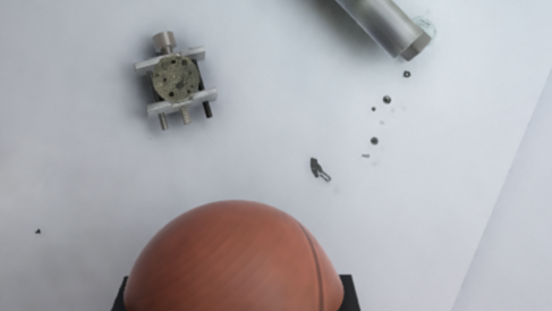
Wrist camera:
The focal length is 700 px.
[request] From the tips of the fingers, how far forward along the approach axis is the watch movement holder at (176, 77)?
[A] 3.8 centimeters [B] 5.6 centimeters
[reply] B
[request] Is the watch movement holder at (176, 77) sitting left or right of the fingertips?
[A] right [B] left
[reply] B
